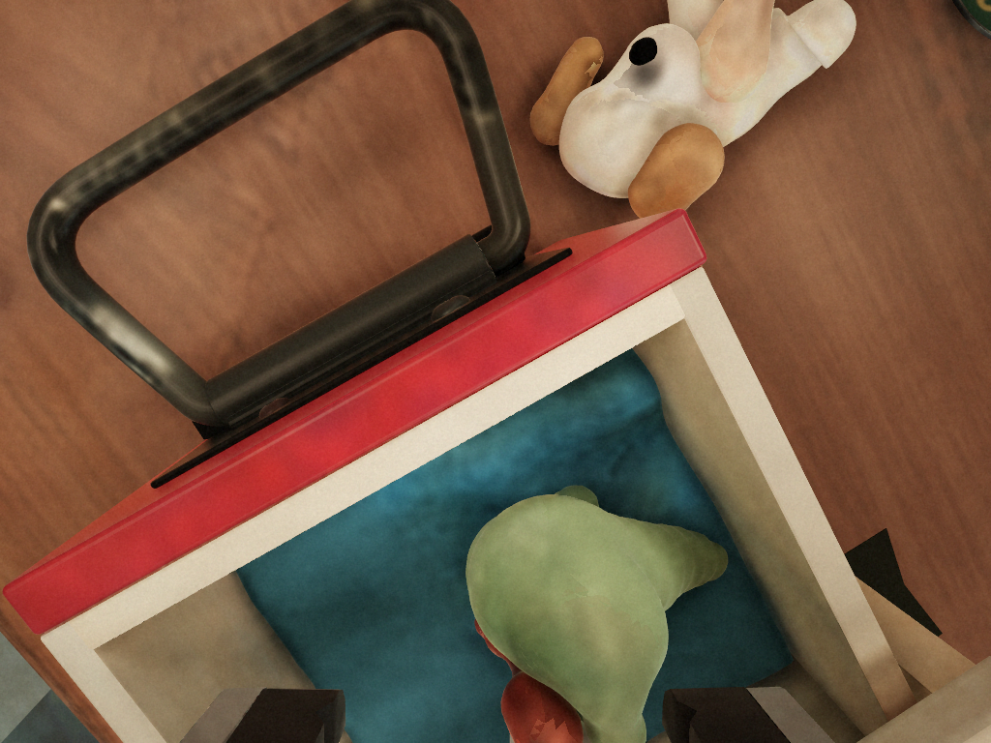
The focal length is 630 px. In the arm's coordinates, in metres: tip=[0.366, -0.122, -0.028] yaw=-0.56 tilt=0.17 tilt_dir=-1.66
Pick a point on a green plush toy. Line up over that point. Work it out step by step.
Green plush toy: pixel (587, 654)
Spot straight below the gripper: (489, 632)
Error right in the image ≈ 0.012 m
Error up in the image ≈ 0.007 m (as if seen from straight overhead; perspective puts the point's pixel below the landing spot)
Image right, in the arm's axes = (cos(yaw), sin(yaw)) = (cos(-0.56), sin(-0.56)) = (0.847, -0.531)
Image up, in the arm's axes = (-sin(yaw), cos(yaw)) = (0.531, 0.847)
Move = error right * image right + error up * image up = 0.012 * (0.847, -0.531) + 0.007 * (0.531, 0.847) = (0.014, 0.000) m
New position = tip + move = (0.366, -0.122) + (0.014, 0.000) = (0.380, -0.122) m
Distance to move = sqrt(0.014^2 + 0.000^2) = 0.014 m
Lined up to begin with (within 0.02 m)? 0.014 < 0.02, so yes
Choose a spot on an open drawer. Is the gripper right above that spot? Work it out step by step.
Open drawer: pixel (396, 382)
Spot straight below the gripper: (489, 632)
Error right in the image ≈ -0.014 m
Error up in the image ≈ 0.045 m
Image right, in the arm's axes = (cos(yaw), sin(yaw)) = (cos(-0.56), sin(-0.56)) = (0.847, -0.531)
Image up, in the arm's axes = (-sin(yaw), cos(yaw)) = (0.531, 0.847)
Move = error right * image right + error up * image up = -0.014 * (0.847, -0.531) + 0.045 * (0.531, 0.847) = (0.012, 0.046) m
New position = tip + move = (0.366, -0.122) + (0.012, 0.046) = (0.378, -0.076) m
Distance to move = sqrt(0.012^2 + 0.046^2) = 0.048 m
Lined up (within 0.02 m)? 0.048 >= 0.02, so no
